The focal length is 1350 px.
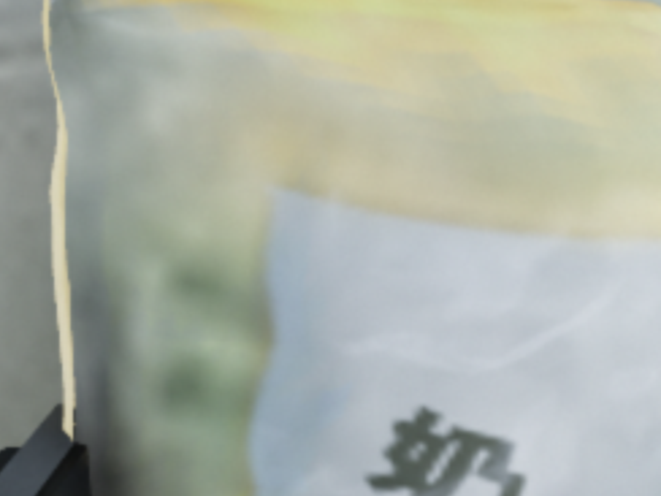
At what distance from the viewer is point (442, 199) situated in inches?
4.78

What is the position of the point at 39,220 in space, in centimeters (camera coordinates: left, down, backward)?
(3.7, -0.4, -17.4)

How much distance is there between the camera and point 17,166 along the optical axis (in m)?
0.171

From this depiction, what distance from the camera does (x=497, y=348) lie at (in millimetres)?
121

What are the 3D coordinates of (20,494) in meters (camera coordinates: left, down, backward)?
(0.028, 0.022, -0.127)

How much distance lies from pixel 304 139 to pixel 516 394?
0.098 ft

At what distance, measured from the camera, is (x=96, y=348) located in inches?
5.21

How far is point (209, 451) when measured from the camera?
129 mm

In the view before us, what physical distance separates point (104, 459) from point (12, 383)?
0.153ft

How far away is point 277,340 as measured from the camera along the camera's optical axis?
0.404 feet

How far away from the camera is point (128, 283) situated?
0.128 m

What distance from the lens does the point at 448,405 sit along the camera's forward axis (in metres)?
0.122

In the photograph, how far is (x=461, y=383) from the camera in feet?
0.397

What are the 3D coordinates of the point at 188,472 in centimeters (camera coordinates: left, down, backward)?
(1.3, 2.1, -13.0)

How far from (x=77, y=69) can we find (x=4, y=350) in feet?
0.206

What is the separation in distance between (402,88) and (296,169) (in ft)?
0.041

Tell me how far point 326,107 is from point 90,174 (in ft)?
0.077

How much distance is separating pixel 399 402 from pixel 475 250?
0.60 inches
